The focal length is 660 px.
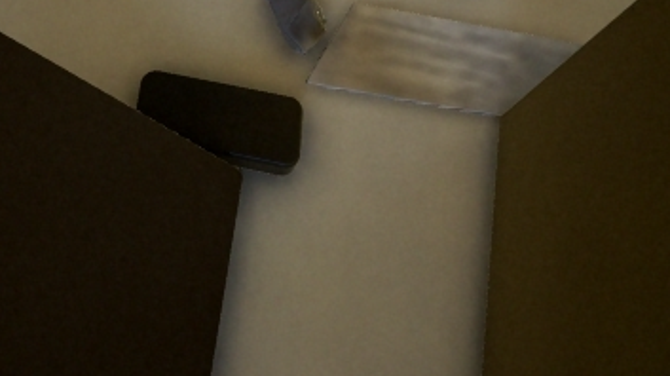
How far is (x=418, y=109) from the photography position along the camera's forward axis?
0.362 m

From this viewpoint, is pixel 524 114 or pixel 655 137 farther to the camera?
pixel 524 114

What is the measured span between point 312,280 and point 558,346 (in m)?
0.112

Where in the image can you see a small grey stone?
[300, 21]

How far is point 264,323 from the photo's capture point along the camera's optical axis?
0.302 meters

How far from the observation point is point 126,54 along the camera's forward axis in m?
0.332

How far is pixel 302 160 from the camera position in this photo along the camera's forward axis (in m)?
0.335

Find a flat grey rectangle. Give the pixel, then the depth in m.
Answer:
(486, 65), 0.379 m

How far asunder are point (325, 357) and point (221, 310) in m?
0.054

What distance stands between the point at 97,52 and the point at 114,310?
148mm

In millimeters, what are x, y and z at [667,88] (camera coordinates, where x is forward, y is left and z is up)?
(236, -116, 35)

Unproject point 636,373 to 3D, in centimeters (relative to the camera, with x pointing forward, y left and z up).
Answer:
(21.8, -9.6, -5.9)

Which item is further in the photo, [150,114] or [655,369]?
[150,114]

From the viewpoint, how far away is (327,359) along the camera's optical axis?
30.3 centimetres

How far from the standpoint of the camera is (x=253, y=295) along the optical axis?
12.02 inches

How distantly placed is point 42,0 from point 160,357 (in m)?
0.198

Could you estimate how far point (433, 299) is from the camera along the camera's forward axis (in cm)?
32.6

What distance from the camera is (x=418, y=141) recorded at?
0.355 meters

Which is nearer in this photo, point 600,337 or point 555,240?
point 600,337
